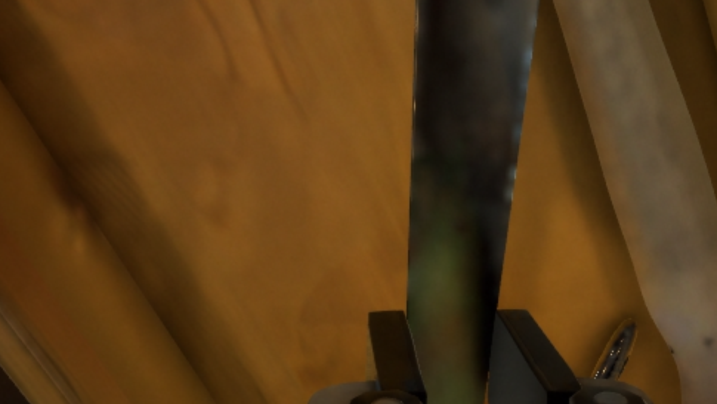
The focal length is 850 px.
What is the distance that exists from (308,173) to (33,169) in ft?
0.326

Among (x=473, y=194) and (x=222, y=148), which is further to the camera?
(x=222, y=148)

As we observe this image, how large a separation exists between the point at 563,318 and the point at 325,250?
0.107 metres

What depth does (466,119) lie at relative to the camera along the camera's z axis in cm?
15.1

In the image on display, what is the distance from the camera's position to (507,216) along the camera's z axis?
0.159m

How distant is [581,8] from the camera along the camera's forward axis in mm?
275

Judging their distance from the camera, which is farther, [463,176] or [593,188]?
[593,188]

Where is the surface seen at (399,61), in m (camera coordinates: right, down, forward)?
(0.015, -0.051, 0.311)

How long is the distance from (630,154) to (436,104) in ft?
0.543

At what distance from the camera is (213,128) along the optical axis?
0.318 m

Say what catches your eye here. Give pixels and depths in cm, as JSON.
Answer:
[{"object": "rolling pin", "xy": [624, 80], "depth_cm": 28.2}, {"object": "metal utensil", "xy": [621, 344], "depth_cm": 35.1}]

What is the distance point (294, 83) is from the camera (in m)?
0.313

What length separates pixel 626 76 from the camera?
0.282 metres

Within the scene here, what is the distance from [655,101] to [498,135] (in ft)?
0.505

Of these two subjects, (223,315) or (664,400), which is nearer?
(223,315)

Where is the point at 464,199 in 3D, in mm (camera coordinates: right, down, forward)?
(20, -1, 157)

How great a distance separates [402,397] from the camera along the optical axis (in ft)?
0.419

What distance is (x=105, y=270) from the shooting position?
32.1 centimetres
